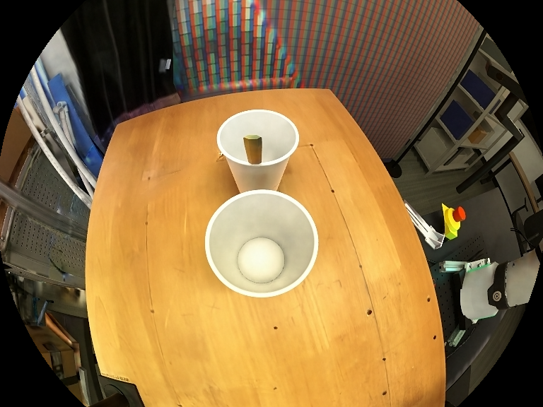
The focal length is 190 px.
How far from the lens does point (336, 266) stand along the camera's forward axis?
0.24m

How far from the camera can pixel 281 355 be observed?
7.35 inches

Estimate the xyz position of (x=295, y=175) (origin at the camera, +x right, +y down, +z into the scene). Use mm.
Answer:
(39, -46, 306)

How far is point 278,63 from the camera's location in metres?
0.55

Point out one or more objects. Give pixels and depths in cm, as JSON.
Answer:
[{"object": "white cup", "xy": [280, 238], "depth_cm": 22.7}, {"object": "yellow pencil", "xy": [253, 150], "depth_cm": 13.3}, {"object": "emergency stop button", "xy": [454, 222], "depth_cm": 34.7}, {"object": "white bracket", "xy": [434, 239], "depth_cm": 37.9}]

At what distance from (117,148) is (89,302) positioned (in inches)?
12.80

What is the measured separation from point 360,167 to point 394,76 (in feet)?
2.48

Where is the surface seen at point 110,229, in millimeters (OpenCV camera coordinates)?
(-275, 44, 241)

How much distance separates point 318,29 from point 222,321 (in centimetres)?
80.9

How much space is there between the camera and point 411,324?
0.656 ft

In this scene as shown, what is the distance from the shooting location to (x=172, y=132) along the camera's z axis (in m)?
0.34

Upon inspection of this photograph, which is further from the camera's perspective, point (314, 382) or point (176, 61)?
point (176, 61)

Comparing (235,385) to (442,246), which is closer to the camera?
(235,385)

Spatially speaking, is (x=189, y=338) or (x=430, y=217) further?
(x=430, y=217)

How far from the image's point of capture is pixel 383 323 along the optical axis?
0.672ft

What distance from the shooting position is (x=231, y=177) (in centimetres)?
29.7

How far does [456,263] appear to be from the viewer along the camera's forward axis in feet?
1.06

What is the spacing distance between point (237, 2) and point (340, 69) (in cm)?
47.8
